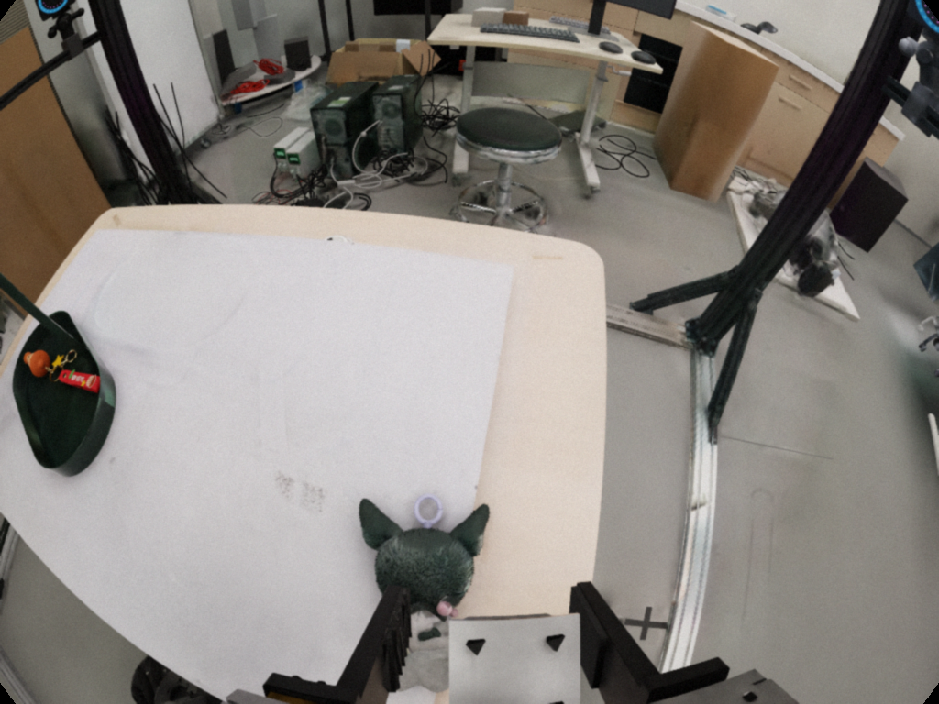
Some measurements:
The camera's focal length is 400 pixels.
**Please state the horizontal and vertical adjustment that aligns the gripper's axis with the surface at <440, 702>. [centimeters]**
The gripper should go 3.3 cm to the left and 15.3 cm down.

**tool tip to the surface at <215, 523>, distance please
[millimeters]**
269 mm, roughly.

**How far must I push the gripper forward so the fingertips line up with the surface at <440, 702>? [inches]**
Close to 3.7 in.

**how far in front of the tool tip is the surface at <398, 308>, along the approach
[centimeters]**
Roughly 23.5 cm ahead of the tips.

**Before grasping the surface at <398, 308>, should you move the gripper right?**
No

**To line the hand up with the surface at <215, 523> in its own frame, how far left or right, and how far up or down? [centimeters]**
The alignment correction needed for the surface at <215, 523> in the gripper frame is 23.5 cm to the left and 2.0 cm down.

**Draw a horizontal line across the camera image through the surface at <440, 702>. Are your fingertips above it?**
Yes.

